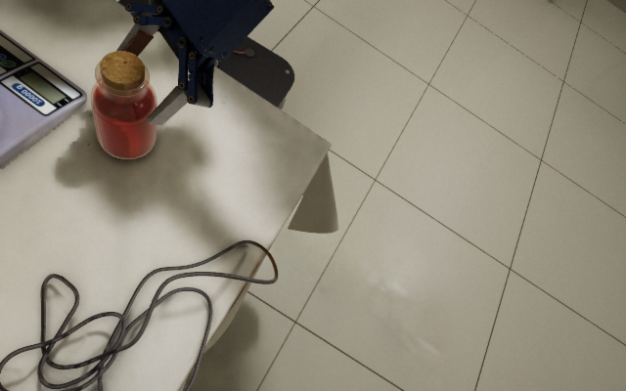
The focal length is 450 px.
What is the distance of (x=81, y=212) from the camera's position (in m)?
0.517

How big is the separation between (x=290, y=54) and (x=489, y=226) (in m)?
1.037

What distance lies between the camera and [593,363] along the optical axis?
1618 millimetres

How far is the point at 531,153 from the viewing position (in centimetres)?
199.7

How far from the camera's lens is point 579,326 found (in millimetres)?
1668

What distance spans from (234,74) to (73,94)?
25.03 inches

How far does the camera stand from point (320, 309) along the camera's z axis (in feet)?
4.499

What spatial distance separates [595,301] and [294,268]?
4.020ft

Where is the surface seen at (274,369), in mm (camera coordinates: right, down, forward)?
(-108, 487, 1253)

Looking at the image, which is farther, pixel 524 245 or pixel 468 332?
pixel 524 245

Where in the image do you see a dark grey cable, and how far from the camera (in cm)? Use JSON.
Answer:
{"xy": [101, 366], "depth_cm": 43.9}

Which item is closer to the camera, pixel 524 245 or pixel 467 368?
pixel 467 368

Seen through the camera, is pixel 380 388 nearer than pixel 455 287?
Yes

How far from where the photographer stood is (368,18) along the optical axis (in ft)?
6.673

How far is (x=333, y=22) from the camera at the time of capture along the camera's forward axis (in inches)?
76.52

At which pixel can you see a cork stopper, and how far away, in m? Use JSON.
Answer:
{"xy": [124, 77], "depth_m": 0.450}

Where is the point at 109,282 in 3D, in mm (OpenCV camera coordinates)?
(-226, 96, 496)

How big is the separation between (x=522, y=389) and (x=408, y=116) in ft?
3.541

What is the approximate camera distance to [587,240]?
187.7 cm
